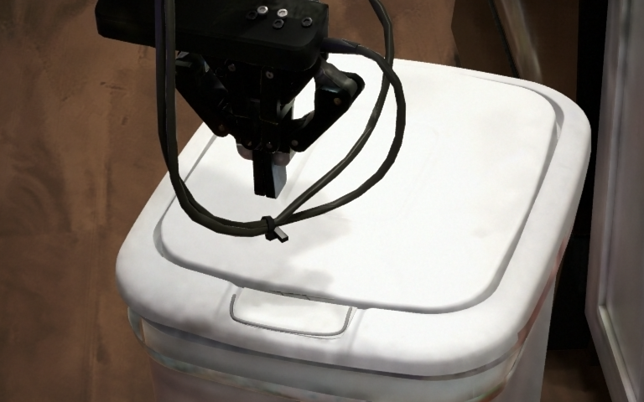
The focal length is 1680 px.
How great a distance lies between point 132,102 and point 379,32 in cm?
41.2

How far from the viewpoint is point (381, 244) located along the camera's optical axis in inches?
48.46

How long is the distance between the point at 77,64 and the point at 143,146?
0.260 meters

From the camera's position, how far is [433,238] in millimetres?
1235

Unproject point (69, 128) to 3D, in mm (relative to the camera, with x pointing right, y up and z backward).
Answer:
(-367, 105, -2443)

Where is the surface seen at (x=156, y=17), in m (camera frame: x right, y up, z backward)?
(-0.081, 0.090, -0.823)

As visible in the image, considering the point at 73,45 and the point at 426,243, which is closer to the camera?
the point at 426,243

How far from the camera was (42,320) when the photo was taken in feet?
6.874

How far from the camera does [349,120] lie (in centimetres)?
136.9

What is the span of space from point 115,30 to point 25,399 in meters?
1.098

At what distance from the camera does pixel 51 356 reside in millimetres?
2040

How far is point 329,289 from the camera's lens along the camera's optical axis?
47.14 inches

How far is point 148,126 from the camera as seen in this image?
244.0cm

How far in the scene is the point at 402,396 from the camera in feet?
3.910

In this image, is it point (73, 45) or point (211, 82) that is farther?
point (73, 45)

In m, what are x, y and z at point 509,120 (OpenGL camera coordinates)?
(0.152, 0.066, -1.363)

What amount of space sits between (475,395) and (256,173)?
24.2 cm

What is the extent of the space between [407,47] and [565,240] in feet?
4.369

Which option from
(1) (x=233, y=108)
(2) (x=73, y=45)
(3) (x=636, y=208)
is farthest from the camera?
(2) (x=73, y=45)

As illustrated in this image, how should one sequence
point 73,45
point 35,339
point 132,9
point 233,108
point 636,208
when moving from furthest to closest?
point 73,45 → point 35,339 → point 636,208 → point 233,108 → point 132,9

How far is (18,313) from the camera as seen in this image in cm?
210.8

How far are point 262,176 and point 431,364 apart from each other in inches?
7.12

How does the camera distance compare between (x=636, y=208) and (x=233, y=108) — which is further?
(x=636, y=208)
